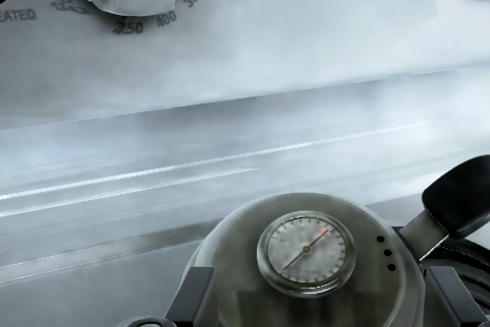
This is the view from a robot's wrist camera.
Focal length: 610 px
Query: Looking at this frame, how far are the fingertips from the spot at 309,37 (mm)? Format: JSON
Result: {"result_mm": 127}
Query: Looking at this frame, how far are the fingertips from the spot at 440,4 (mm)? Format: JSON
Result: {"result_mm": 166}
